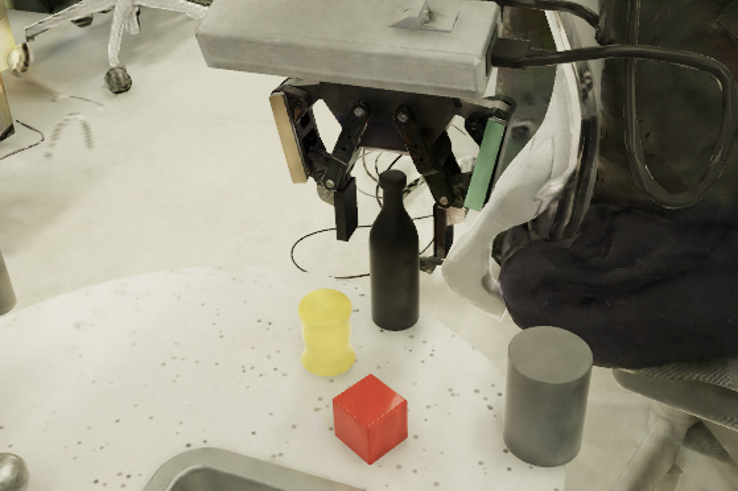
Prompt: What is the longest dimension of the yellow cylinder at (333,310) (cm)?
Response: 5.4

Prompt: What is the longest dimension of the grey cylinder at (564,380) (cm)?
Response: 7.4

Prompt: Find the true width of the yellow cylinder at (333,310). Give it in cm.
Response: 2.9

